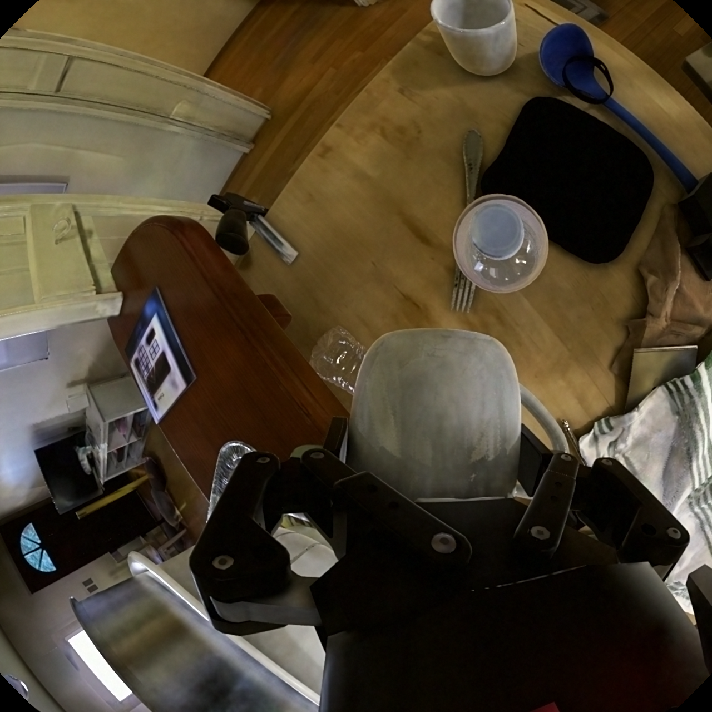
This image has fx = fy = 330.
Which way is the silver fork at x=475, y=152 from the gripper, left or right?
With respect to the fingers, the silver fork at x=475, y=152 is located on the right.
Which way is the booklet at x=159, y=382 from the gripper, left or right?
With respect to the fingers, the booklet at x=159, y=382 is located on the left.
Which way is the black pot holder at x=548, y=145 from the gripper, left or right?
With respect to the fingers, the black pot holder at x=548, y=145 is located on the right.
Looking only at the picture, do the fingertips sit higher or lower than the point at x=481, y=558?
In the picture, the fingertips appear higher than the point at x=481, y=558.
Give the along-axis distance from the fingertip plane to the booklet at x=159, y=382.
The approach-axis offset between the TCP and the booklet at x=159, y=382 is 19.7 centimeters.
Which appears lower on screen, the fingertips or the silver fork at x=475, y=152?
The fingertips are lower in the 2D image.
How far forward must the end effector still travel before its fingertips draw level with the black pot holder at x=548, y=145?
Counting only the direction the gripper points, the black pot holder at x=548, y=145 is ahead of the jaw tips by 14.7 centimeters.
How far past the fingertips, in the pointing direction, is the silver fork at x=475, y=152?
For the fingertips to be even with the silver fork at x=475, y=152, the arm must advance 18.8 centimeters.
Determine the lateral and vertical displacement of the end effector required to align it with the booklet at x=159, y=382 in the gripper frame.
The in-plane displacement from the gripper axis to the booklet at x=159, y=382 amounts to 30.8 centimeters left and 4.7 centimeters down.
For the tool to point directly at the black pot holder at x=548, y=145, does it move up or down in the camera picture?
To aim directly at the black pot holder at x=548, y=145, the end effector must shift, in its own camera frame, up.
